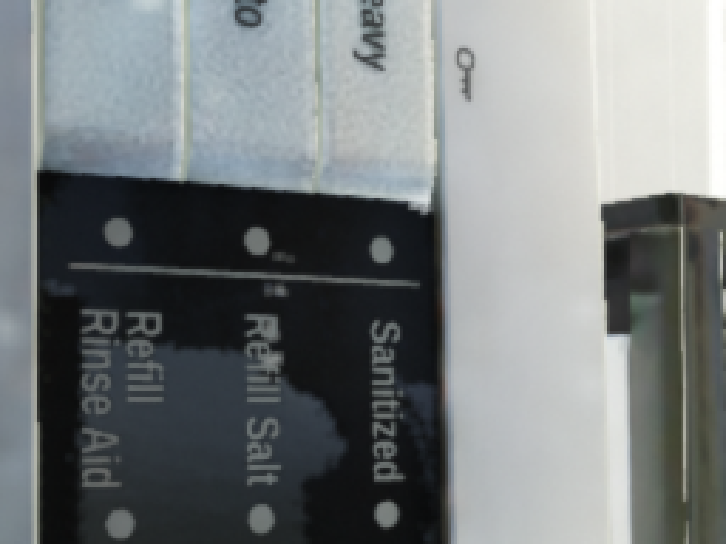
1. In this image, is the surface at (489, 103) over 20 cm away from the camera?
no
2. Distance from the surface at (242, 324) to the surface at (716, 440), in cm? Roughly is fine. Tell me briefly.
That's roughly 93 cm.
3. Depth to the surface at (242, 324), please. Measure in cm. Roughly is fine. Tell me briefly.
Close to 14 cm.
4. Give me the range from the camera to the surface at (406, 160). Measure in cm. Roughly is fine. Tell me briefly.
About 15 cm from the camera.
